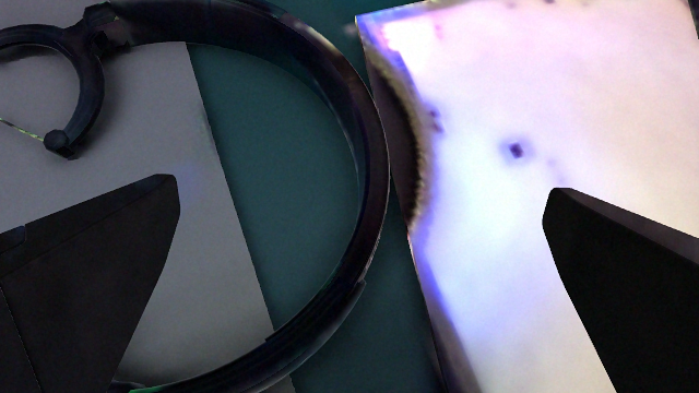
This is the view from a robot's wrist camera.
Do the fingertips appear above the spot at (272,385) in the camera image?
Yes

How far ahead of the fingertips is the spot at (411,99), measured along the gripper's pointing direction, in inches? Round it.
4 inches

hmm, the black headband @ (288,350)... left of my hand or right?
Left

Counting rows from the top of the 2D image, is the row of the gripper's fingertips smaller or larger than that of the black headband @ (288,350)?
Smaller

